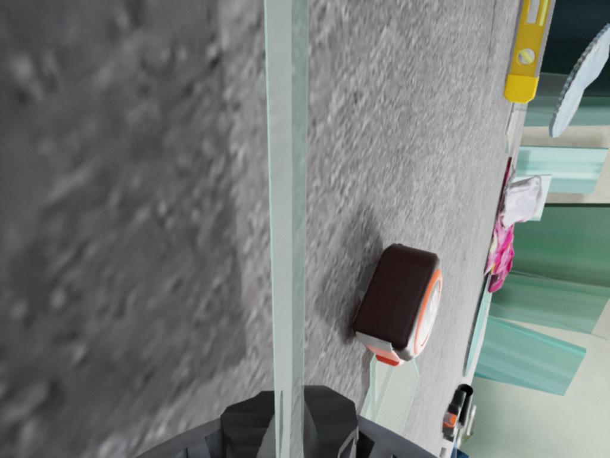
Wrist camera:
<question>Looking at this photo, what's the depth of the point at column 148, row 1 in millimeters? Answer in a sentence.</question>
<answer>From where the picture was taken, the point at column 148, row 1 is about 101 mm away.</answer>
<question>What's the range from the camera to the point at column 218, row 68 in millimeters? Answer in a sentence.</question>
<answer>Along the camera's viewing axis, the point at column 218, row 68 is 126 mm out.</answer>
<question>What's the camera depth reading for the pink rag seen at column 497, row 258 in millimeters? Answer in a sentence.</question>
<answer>Measured from the camera, the pink rag seen at column 497, row 258 is 1189 mm away.</answer>
